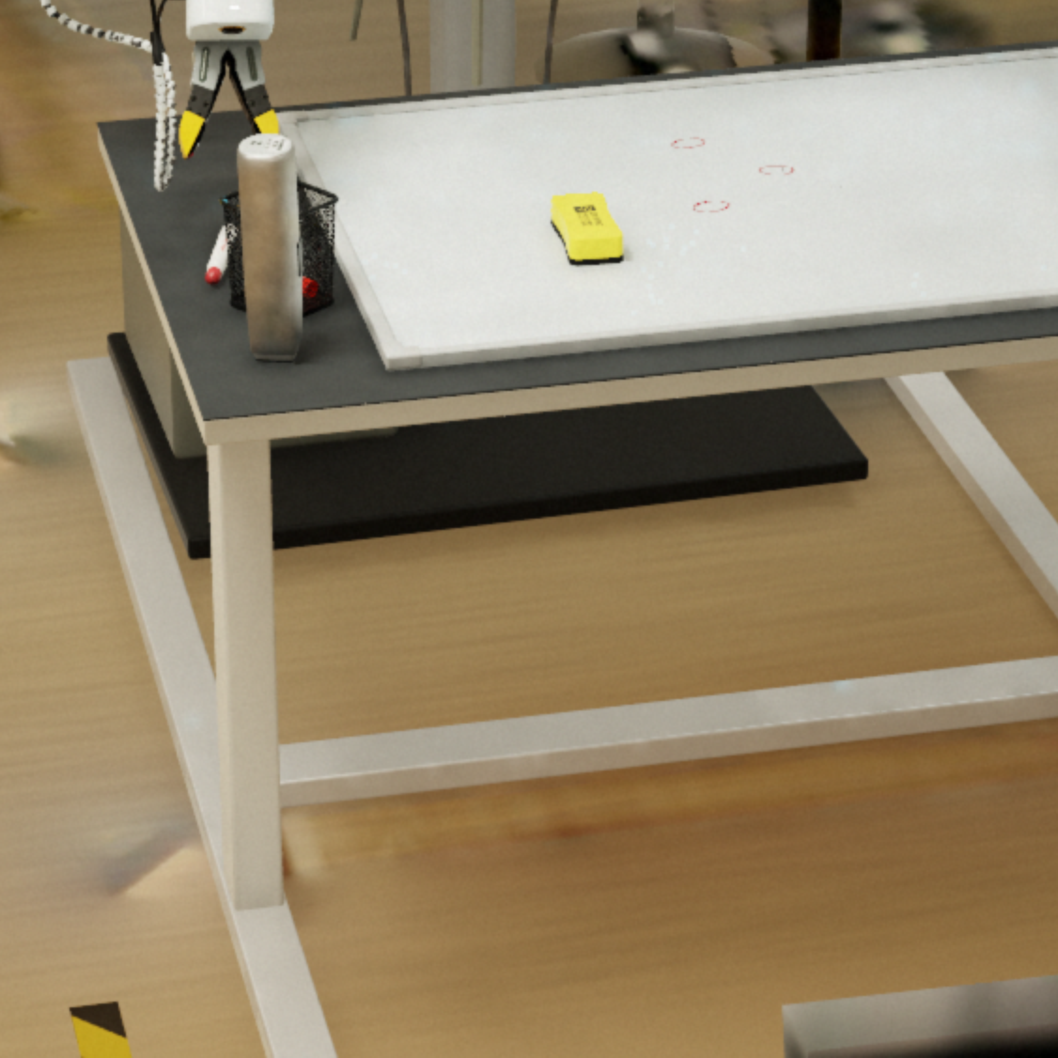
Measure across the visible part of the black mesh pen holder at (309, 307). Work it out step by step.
True size ~ 11.4 cm
Edge pixels: (317, 186), (317, 311)
Size in pixels = 311 - 186 = 125 px
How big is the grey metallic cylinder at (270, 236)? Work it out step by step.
True size ~ 21.1 cm
Edge pixels: (264, 133), (279, 362)
Size in pixels = sqrt((279 - 264)**2 + (362 - 133)**2) = 229 px
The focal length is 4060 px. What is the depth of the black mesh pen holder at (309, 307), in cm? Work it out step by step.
Depth = focal length * true size / size in pixels = 4060 * 11.4 / 125 = 370.3 cm
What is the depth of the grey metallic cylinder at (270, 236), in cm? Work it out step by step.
Depth = focal length * true size / size in pixels = 4060 * 21.1 / 229 = 374.1 cm
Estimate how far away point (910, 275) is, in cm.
373.7
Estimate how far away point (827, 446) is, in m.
4.967
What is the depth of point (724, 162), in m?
3.988
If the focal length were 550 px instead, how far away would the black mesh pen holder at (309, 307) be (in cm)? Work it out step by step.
Depth = focal length * true size / size in pixels = 550 * 11.4 / 125 = 50.2 cm
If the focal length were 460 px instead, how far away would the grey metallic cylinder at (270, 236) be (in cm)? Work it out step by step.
Depth = focal length * true size / size in pixels = 460 * 21.1 / 229 = 42.4 cm
